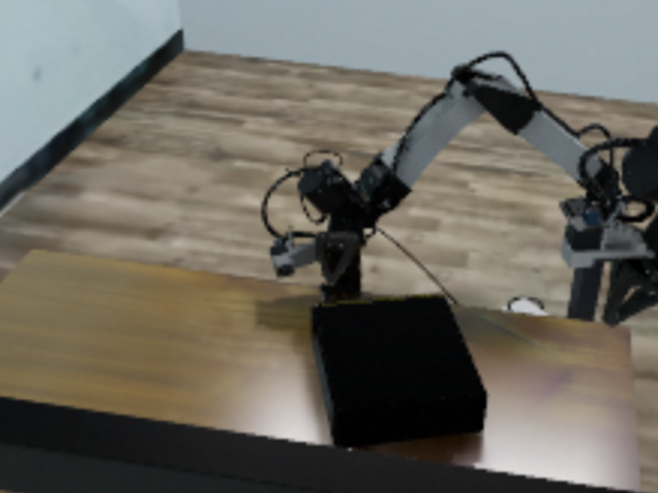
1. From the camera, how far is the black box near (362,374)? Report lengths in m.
1.28
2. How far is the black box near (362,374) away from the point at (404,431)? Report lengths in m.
0.10
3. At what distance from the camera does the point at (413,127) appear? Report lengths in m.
1.52
